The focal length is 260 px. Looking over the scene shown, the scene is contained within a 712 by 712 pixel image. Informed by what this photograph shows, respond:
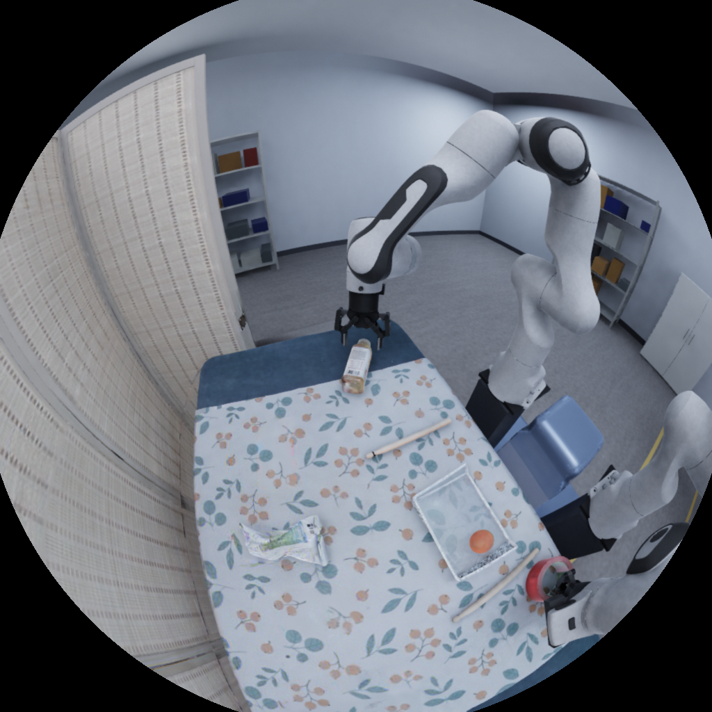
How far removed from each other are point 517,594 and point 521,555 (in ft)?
0.30

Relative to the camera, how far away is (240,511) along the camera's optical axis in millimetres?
452

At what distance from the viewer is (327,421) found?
2.074 ft

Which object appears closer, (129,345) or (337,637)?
(337,637)

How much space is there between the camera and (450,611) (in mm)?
291

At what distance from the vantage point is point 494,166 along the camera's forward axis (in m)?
0.30

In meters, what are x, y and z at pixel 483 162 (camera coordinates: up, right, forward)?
(0.311, 0.205, 0.297)

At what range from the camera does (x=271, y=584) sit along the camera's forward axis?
341mm

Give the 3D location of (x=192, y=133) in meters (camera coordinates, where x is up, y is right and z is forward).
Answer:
(0.565, -0.417, 0.386)

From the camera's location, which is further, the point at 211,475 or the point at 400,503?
the point at 211,475

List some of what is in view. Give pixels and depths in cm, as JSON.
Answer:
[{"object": "drink bottle", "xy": [355, 363], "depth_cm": 69.8}, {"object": "red tape roll", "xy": [535, 583], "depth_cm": 27.1}, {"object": "white wire mesh tray", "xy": [448, 500], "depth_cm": 46.8}, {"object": "wooden stick", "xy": [395, 444], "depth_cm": 56.5}]

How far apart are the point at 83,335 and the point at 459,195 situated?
0.93 m

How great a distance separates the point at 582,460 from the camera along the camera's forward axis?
0.45 metres

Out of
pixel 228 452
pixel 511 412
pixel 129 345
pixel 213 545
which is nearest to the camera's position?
pixel 213 545

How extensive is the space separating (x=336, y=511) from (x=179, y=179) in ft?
2.95

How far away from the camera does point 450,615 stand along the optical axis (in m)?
0.28

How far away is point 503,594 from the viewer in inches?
11.54

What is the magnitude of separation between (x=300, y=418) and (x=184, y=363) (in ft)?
1.91
